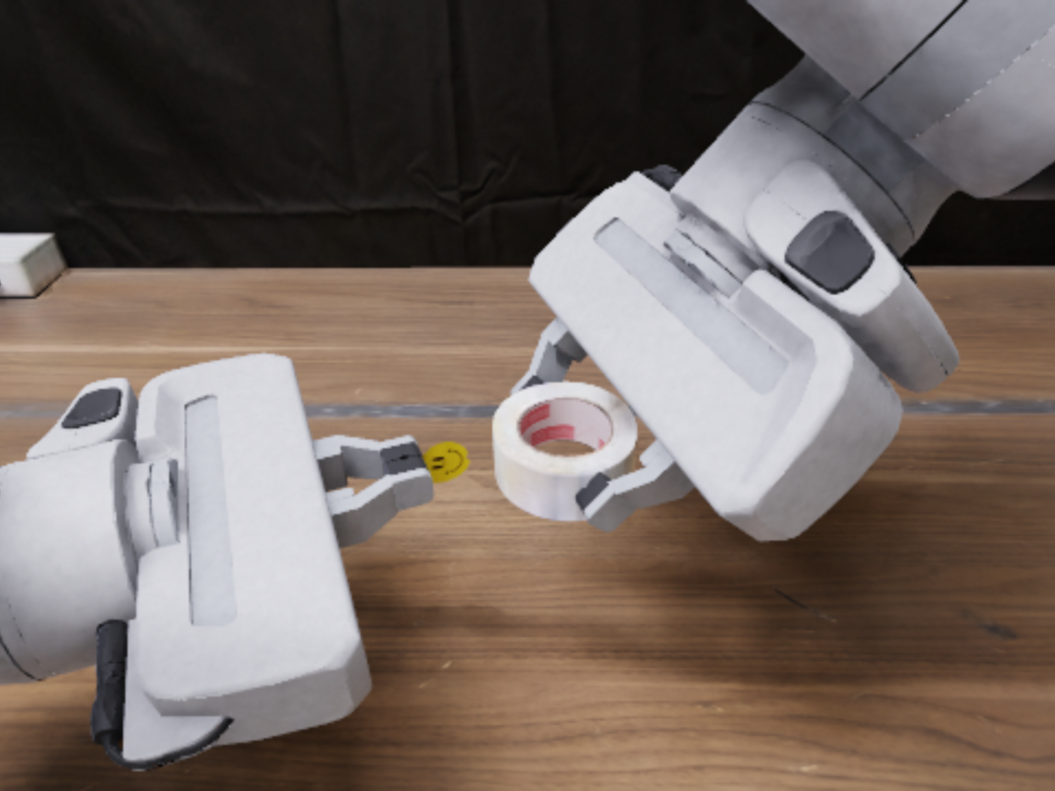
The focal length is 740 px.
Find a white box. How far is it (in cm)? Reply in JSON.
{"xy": [25, 260], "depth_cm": 79.5}
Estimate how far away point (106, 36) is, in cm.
71.2
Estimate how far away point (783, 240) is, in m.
0.263
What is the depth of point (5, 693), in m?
0.432
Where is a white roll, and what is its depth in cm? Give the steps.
Position in the image: (554, 499)
Opposite edges: (495, 451), (635, 451)
Span in pixels = 635 - 495 = 140 px
Physical span ~ 6.1 cm
Distance = focal length * physical span / span in pixels = 740 * 6.1 / 140 = 32.2 cm
